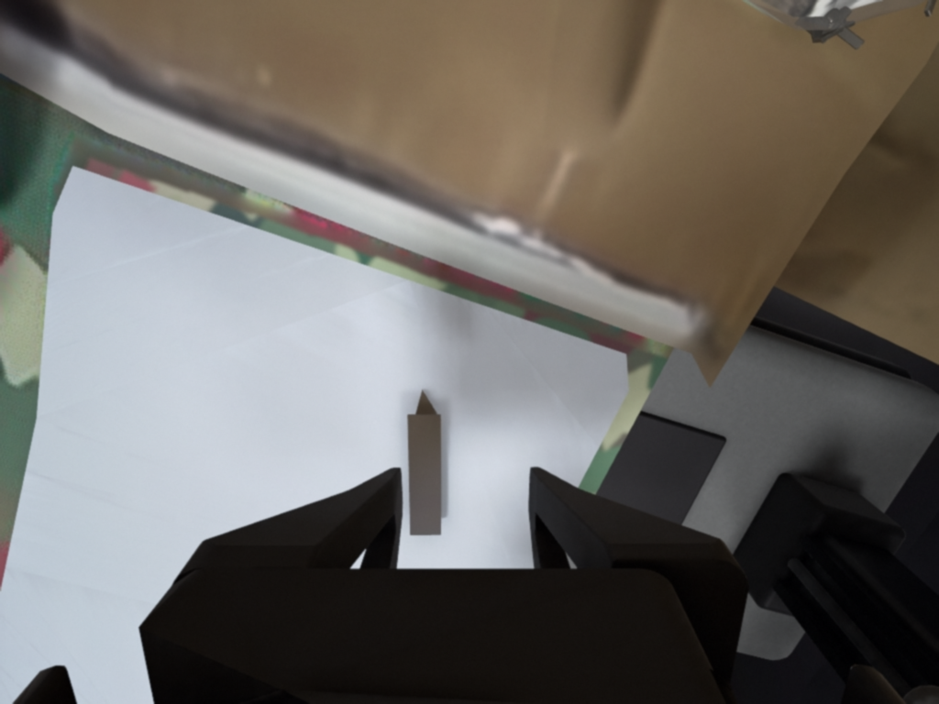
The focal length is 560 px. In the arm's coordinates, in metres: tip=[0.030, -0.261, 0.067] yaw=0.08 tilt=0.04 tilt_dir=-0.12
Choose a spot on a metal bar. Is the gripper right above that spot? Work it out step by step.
Metal bar: pixel (424, 467)
Spot straight below the gripper: (461, 406)
Error right in the image ≈ -0.014 m
Error up in the image ≈ -0.020 m
Image right, in the arm's axes = (cos(yaw), sin(yaw)) = (cos(0.08), sin(0.08)) = (0.997, 0.080)
Image up, in the arm's axes = (-sin(yaw), cos(yaw)) = (-0.080, 0.997)
Move = error right · image right + error up · image up = -0.014 · (0.997, 0.080) + (-0.020) · (-0.080, 0.997) = (-0.012, -0.021) m
New position = tip + move = (0.030, -0.261) + (-0.012, -0.021) = (0.018, -0.282) m
Distance to move = √((-0.012)² + (-0.021)²) = 0.024 m
Lined up (within 0.02 m)? 0.024 ≥ 0.02, so no
